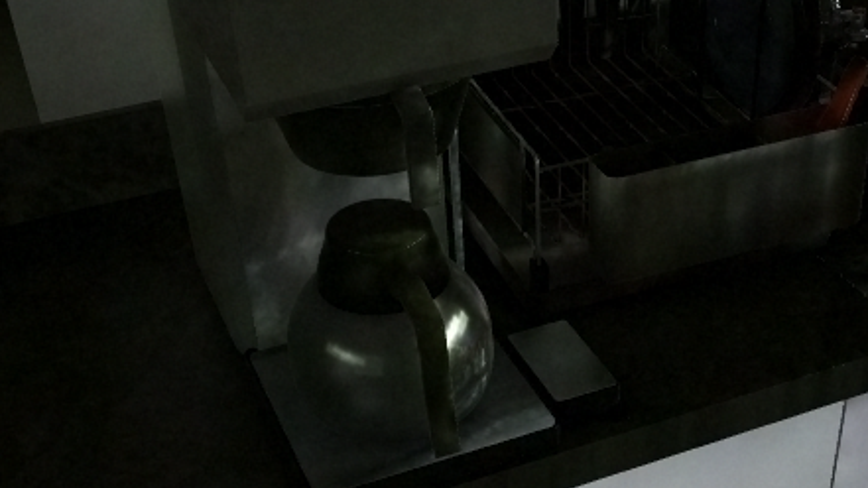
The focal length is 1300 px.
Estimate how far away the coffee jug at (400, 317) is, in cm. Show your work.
True span ≈ 18.1 cm
Opposite edges: (353, 438), (434, 231)
Apparent span = √((434 - 353)² + (438 - 231)²) = 222 px
Depth = focal length · true span / apparent span = 1300 · 18.1 / 222 = 106.0 cm
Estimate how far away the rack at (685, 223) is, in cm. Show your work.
True span ≈ 27.4 cm
Opposite edges: (588, 219), (867, 159)
Apparent span = √((867 - 588)² + (219 - 159)²) = 285 px
Depth = focal length · true span / apparent span = 1300 · 27.4 / 285 = 125.0 cm
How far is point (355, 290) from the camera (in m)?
1.006
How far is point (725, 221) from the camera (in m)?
1.194
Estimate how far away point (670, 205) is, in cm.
116.1
